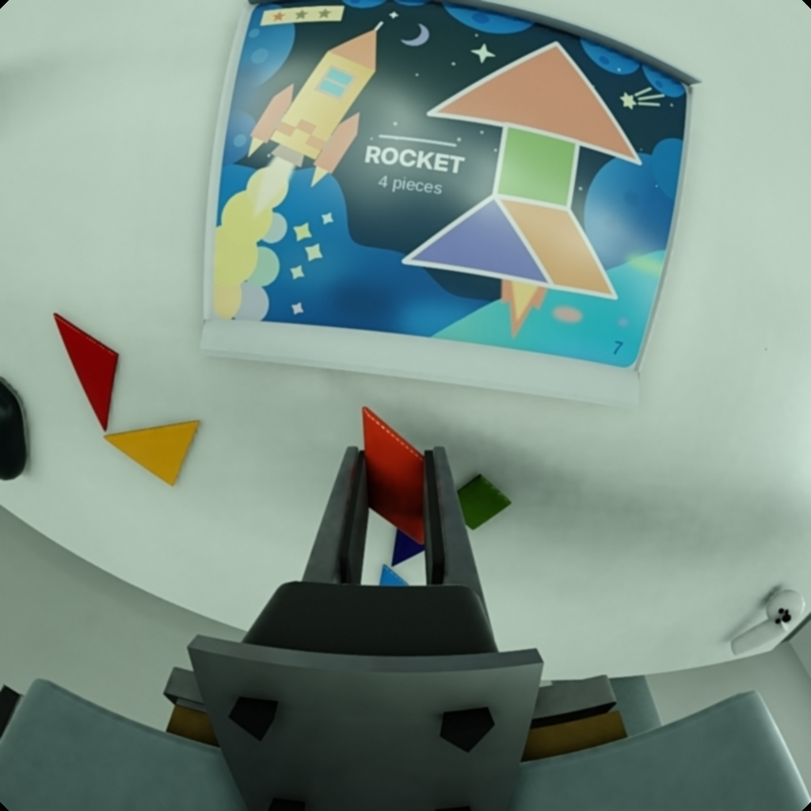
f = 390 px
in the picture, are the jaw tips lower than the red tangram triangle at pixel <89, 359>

Yes.

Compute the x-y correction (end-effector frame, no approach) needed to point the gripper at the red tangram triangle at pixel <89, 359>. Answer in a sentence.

The move is 18.0 centimeters left and 3.5 centimeters up.

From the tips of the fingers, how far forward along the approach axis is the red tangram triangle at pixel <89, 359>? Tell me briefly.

5.3 centimeters or so.

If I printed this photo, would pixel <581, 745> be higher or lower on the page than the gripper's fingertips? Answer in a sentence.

In the photo, pixel <581, 745> appears lower than the gripper's fingertips.

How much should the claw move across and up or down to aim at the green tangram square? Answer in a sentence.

That's 4.5 centimeters right and 5.7 centimeters down.

